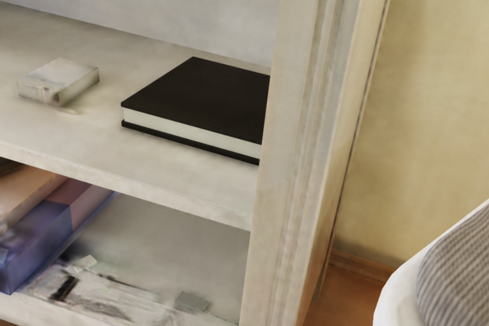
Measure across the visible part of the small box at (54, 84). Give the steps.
True size ≈ 7.4 cm
Opposite edges: (28, 98), (90, 65)
Size in the image = √((90 - 28)² + (98 - 65)²) = 70 px
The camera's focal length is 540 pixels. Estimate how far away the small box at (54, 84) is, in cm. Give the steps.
Depth = focal length · true size / size in the image = 540 · 7.4 / 70 = 57.1 cm
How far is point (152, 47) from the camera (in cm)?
69.7
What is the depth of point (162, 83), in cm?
56.1
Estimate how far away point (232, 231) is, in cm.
69.6
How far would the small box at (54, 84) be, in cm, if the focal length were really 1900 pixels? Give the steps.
Depth = focal length · true size / size in the image = 1900 · 7.4 / 70 = 200.9 cm
